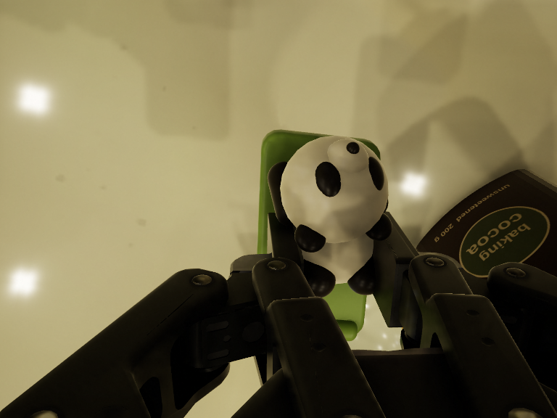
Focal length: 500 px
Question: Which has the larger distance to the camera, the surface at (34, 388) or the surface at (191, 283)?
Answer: The surface at (191, 283)

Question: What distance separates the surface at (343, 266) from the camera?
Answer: ~15.6 centimetres

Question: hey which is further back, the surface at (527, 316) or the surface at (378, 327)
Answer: The surface at (378, 327)

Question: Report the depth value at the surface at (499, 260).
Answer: ~25.8 centimetres

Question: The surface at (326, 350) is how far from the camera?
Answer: ~8.8 centimetres

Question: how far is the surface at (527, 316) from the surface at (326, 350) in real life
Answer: ~6.2 centimetres

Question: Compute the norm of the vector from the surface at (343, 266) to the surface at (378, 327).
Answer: ~19.5 centimetres

